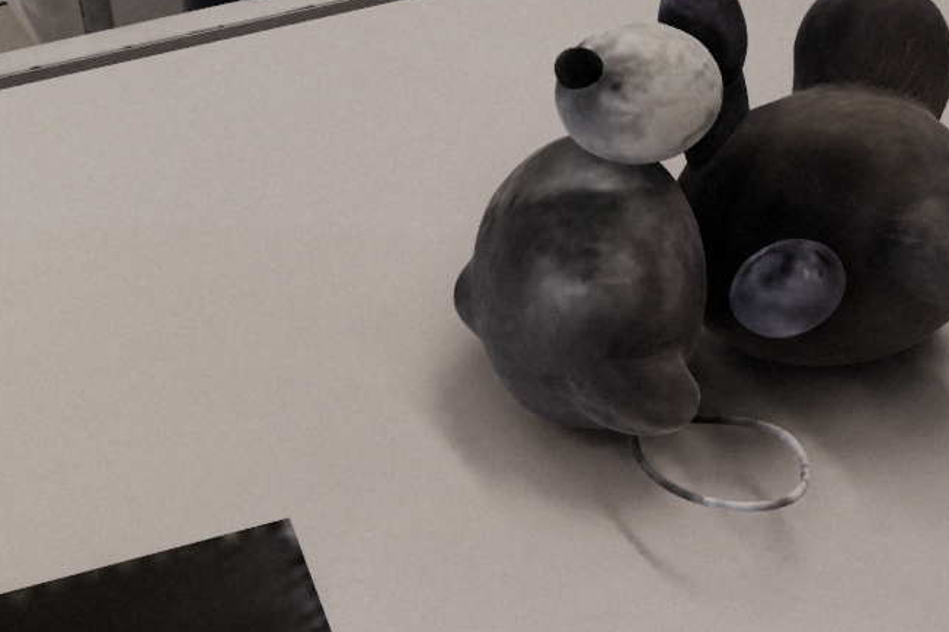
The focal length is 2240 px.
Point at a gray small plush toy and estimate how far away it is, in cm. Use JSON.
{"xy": [830, 246], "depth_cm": 24.8}
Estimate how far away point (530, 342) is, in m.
0.247
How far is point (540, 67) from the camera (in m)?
0.345
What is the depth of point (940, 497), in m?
0.243
